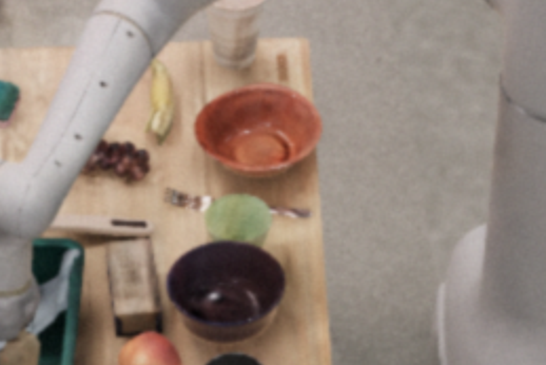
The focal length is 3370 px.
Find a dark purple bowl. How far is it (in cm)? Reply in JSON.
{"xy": [235, 285], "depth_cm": 417.6}
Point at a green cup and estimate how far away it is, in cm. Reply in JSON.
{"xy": [222, 222], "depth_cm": 423.6}
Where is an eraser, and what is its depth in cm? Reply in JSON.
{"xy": [138, 258], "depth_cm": 417.5}
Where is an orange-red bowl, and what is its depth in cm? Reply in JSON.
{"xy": [245, 125], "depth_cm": 439.8}
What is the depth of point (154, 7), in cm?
397.2
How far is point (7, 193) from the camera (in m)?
3.782
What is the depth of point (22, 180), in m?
3.783
